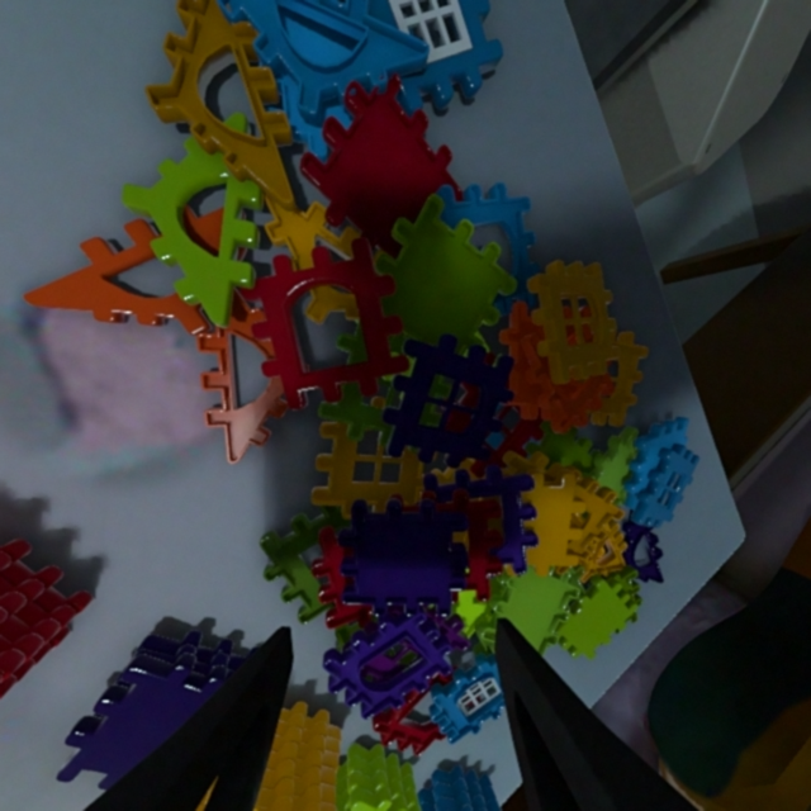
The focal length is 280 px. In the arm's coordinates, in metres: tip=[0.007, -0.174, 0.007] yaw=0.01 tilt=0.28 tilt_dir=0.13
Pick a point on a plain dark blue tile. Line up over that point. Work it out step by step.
Plain dark blue tile: at (397, 559)
Where the gripper would land: (373, 555)
Offset right in the picture: about 0.010 m
Offset up in the picture: about -0.002 m
Picture right, in the arm's axes = (cos(yaw), sin(yaw)) = (cos(0.01), sin(0.01)) = (1.000, 0.010)
Picture up, in the arm's axes = (-sin(yaw), cos(yaw)) = (-0.010, 1.000)
Move = offset right * picture right + offset up * picture up = 0.010 * (1.000, 0.010) + (-0.002) * (-0.010, 1.000) = (0.010, -0.002) m
Target = tip + move = (0.007, -0.174) + (0.010, -0.002) = (0.017, -0.176) m
Length of the move = sqrt(0.010^2 + (-0.002)^2) = 0.010 m
Lined up before moving (within 0.02 m)? 0.010 < 0.02, so yes
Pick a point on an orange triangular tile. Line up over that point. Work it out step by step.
Orange triangular tile: at (113, 309)
Where the gripper would land: (373, 555)
Offset right in the picture: about -0.083 m
Offset up in the picture: about 0.100 m
Picture right, in the arm's axes = (cos(yaw), sin(yaw)) = (cos(0.01), sin(0.01)) = (1.000, 0.010)
Picture up, in the arm's axes = (-sin(yaw), cos(yaw)) = (-0.010, 1.000)
Move = offset right * picture right + offset up * picture up = -0.083 * (1.000, 0.010) + 0.100 * (-0.010, 1.000) = (-0.084, 0.099) m
Target = tip + move = (0.007, -0.174) + (-0.084, 0.099) = (-0.077, -0.075) m
Length of the move = sqrt((-0.084)^2 + 0.099^2) = 0.130 m
Lined up before moving (within 0.02 m)? 0.130 >= 0.02, so no
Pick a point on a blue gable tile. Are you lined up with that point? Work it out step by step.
Blue gable tile: at (407, 51)
Where the gripper would land: (373, 555)
Offset right in the picture: about 0.017 m
Offset up in the picture: about 0.188 m
Picture right, in the arm's axes = (cos(yaw), sin(yaw)) = (cos(0.01), sin(0.01)) = (1.000, 0.010)
Picture up, in the arm's axes = (-sin(yaw), cos(yaw)) = (-0.010, 1.000)
Move = offset right * picture right + offset up * picture up = 0.017 * (1.000, 0.010) + 0.188 * (-0.010, 1.000) = (0.015, 0.188) m
Target = tip + move = (0.007, -0.174) + (0.015, 0.188) = (0.022, 0.014) m
Length of the move = sqrt(0.015^2 + 0.188^2) = 0.189 m
Lined up (within 0.02 m)? 0.189 >= 0.02, so no
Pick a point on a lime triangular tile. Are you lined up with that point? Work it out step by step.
Lime triangular tile: at (204, 289)
Where the gripper would land: (373, 555)
Offset right in the picture: about -0.052 m
Offset up in the picture: about 0.106 m
Picture right, in the arm's axes = (cos(yaw), sin(yaw)) = (cos(0.01), sin(0.01)) = (1.000, 0.010)
Picture up, in the arm's axes = (-sin(yaw), cos(yaw)) = (-0.010, 1.000)
Move = offset right * picture right + offset up * picture up = -0.052 * (1.000, 0.010) + 0.106 * (-0.010, 1.000) = (-0.053, 0.105) m
Target = tip + move = (0.007, -0.174) + (-0.053, 0.105) = (-0.046, -0.069) m
Length of the move = sqrt((-0.053)^2 + 0.105^2) = 0.118 m
Lined up (within 0.02 m)? 0.118 >= 0.02, so no
